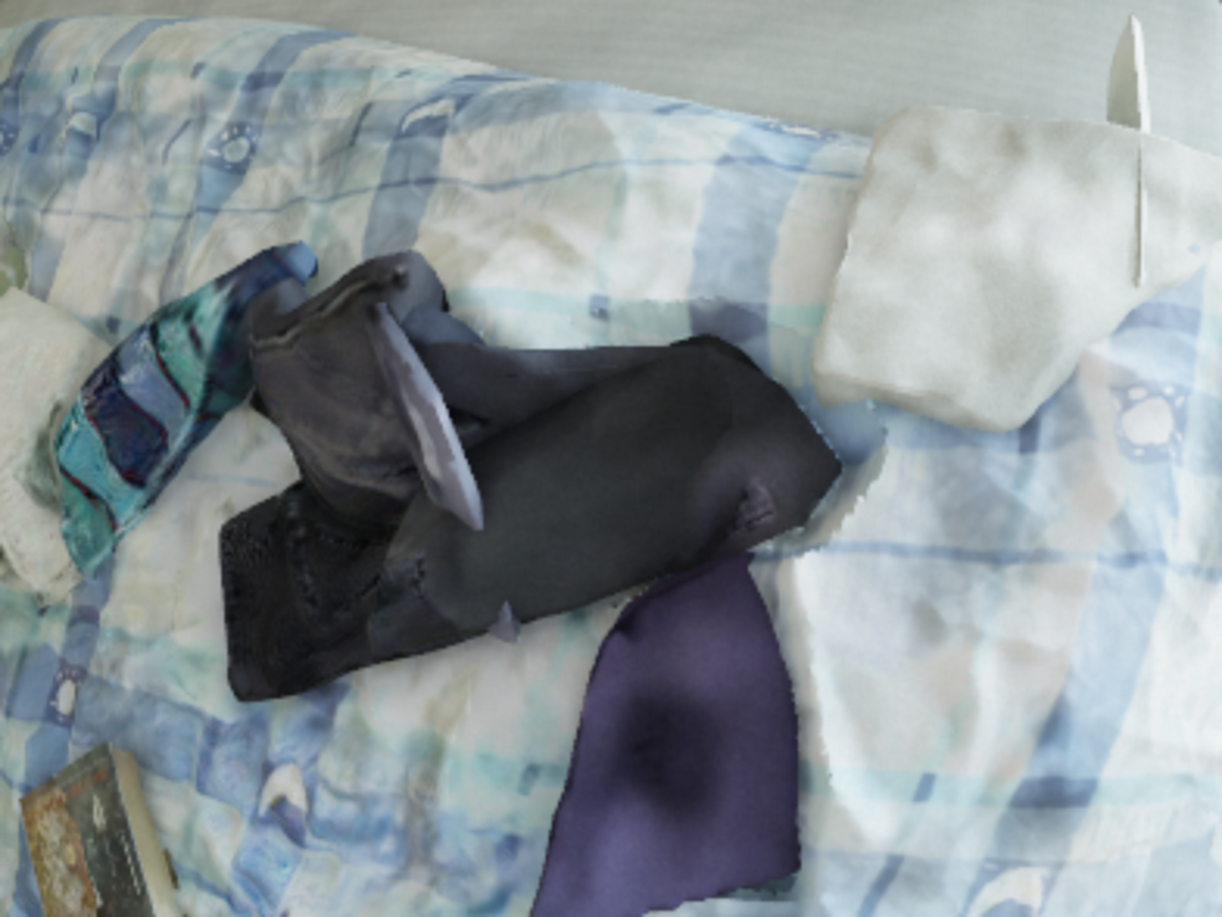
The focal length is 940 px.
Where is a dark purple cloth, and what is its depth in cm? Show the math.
Location: (699, 644)
Opposite edges: (610, 630), (681, 904)
Size in the image = √((681 - 610)² + (904 - 630)²) = 283 px
Real size ≈ 19.5 cm
Distance = focal length × real size / size in the image = 940 × 19.5 / 283 = 64.8 cm
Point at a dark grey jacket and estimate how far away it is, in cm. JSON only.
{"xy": [400, 366], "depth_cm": 60.2}
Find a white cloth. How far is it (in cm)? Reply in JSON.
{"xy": [32, 391], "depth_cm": 87.9}
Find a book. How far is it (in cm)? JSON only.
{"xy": [104, 893], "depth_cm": 74.9}
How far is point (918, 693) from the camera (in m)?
0.566
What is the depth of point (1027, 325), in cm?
51.8
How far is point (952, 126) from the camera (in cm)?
59.6
